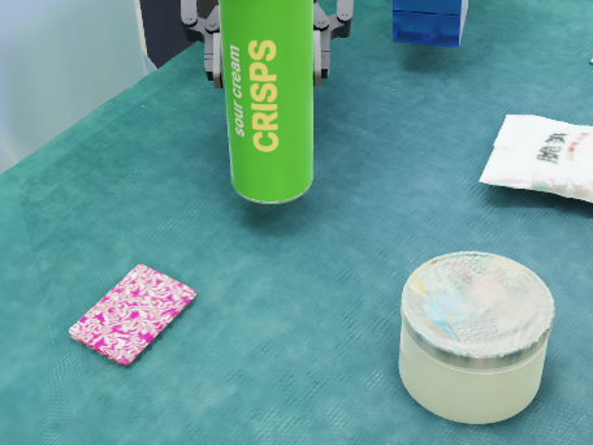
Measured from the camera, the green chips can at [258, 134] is seventy-four centimetres away.
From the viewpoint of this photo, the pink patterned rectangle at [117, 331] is seventy-four centimetres away.
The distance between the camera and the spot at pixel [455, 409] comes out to sixty-seven centimetres.
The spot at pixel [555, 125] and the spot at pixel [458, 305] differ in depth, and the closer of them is the spot at pixel [458, 305].
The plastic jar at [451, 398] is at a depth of sixty-six centimetres.
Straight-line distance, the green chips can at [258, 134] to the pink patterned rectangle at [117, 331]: eighteen centimetres.
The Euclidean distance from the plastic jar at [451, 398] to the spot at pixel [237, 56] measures twenty-eight centimetres.
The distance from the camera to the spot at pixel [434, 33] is ninety-four centimetres.
